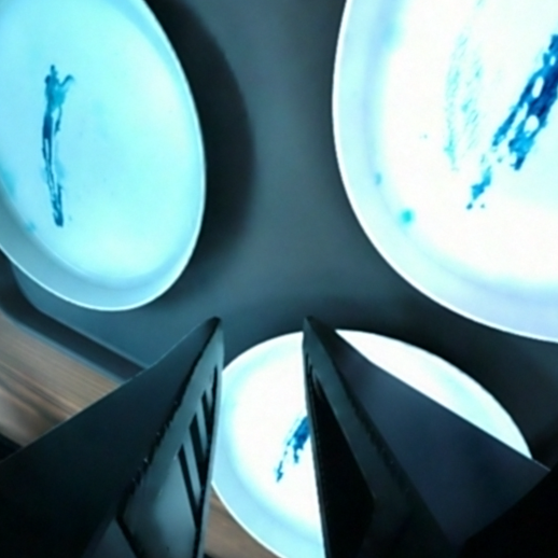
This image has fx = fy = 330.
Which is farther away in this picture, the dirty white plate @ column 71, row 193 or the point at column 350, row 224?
Probably the dirty white plate @ column 71, row 193.
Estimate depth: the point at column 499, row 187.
I'd estimate 5.4 in.
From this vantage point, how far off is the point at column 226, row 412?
Close to 8.7 in.
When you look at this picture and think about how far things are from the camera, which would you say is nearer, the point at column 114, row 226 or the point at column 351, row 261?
Should be the point at column 351, row 261.
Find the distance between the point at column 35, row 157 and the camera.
Roughly 8.0 in.
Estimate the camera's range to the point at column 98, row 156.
Estimated at 7.5 in.
